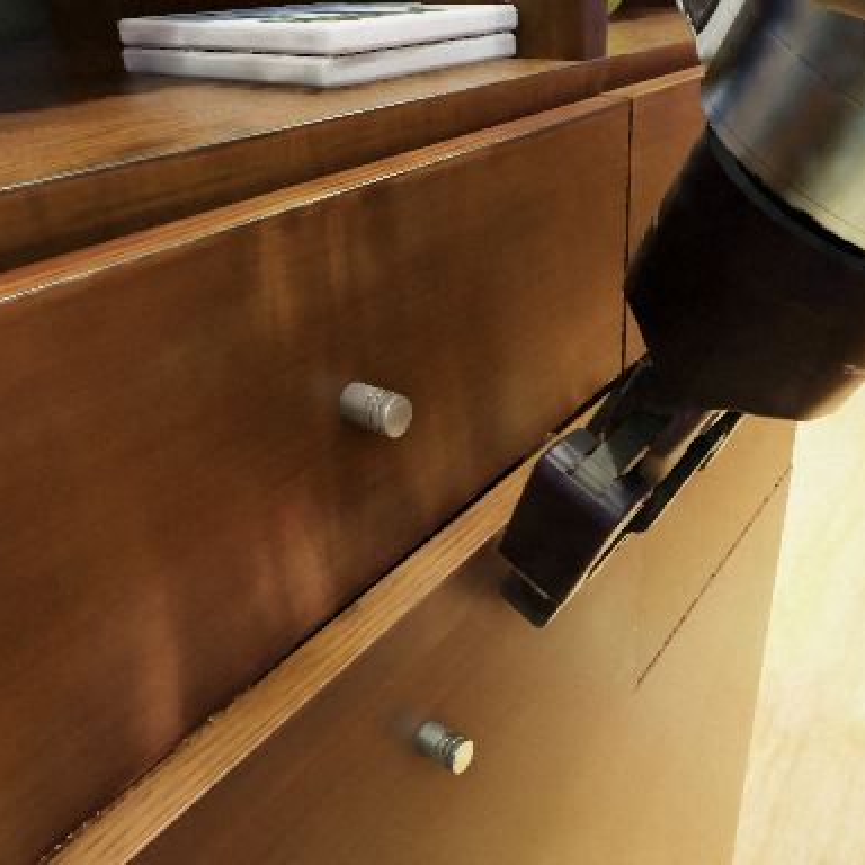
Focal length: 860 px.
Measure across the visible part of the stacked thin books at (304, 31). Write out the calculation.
True size: about 14.2 cm
Edge pixels: (119, 31), (506, 31)
Apparent size = 506 - 119 = 387 px
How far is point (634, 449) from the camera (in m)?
0.231
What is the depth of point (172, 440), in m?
0.192
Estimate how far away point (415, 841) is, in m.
0.306
